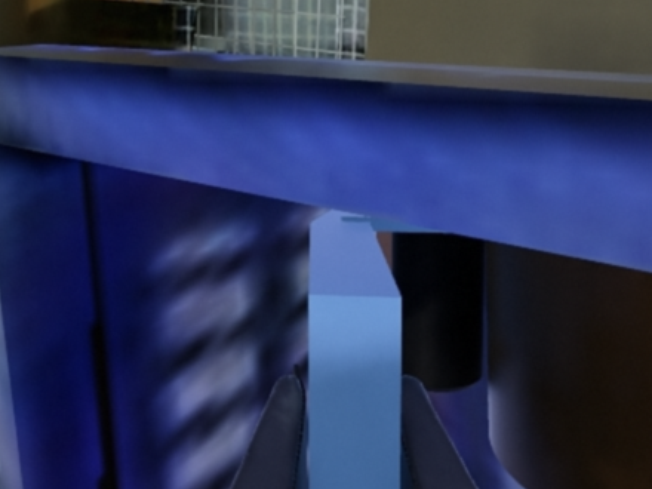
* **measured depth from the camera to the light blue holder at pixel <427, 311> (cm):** 18
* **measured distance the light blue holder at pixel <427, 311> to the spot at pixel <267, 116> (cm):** 11
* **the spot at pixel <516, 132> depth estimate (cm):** 7
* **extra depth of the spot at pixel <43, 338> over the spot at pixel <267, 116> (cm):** 6
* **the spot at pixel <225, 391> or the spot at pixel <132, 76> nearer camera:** spot at pixel <132, 76>
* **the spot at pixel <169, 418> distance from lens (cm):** 17
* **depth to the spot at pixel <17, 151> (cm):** 13
